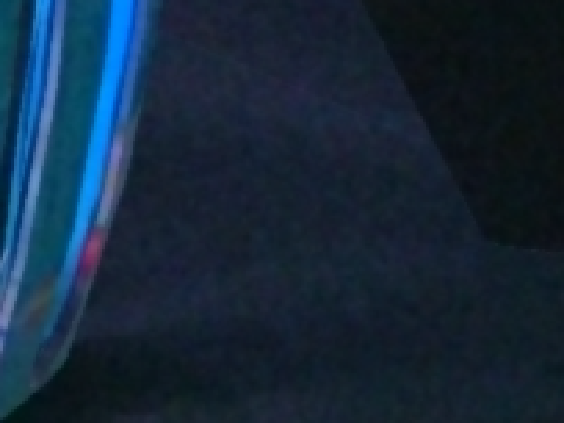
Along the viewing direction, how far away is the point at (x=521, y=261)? 35.6 inches
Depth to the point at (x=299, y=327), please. 34.5 inches
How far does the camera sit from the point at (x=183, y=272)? 35.5 inches
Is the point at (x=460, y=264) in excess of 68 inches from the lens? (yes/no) no
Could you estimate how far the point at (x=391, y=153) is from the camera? 37.6 inches
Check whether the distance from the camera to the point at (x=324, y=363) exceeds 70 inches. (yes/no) no
